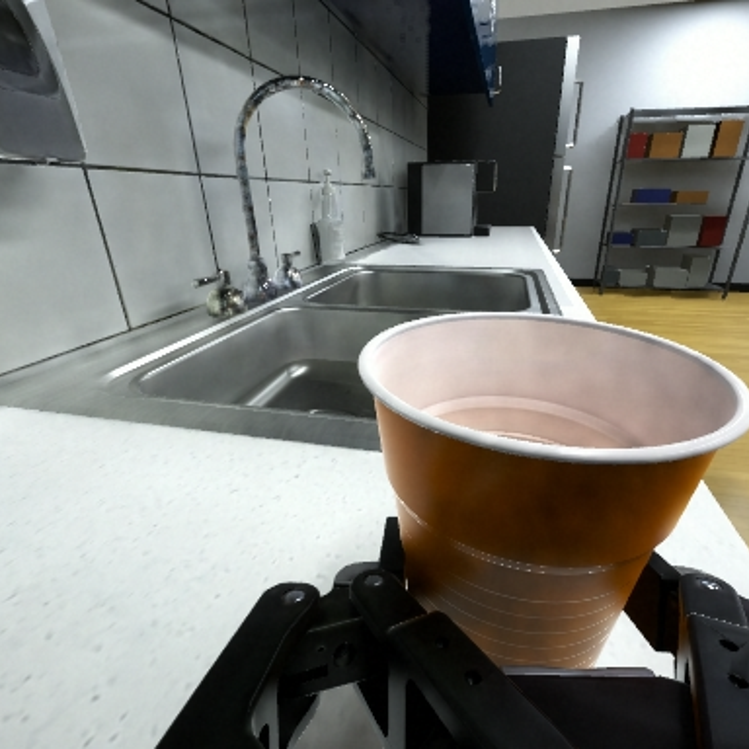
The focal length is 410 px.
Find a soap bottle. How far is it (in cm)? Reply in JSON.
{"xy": [332, 221], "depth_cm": 104.3}
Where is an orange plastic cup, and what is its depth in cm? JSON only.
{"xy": [570, 441], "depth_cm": 15.0}
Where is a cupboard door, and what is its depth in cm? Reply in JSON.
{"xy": [473, 22], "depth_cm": 104.8}
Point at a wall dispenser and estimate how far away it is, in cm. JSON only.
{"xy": [18, 98], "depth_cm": 32.5}
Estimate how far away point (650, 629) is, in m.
0.114
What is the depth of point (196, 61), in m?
0.642
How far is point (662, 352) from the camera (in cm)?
12.2
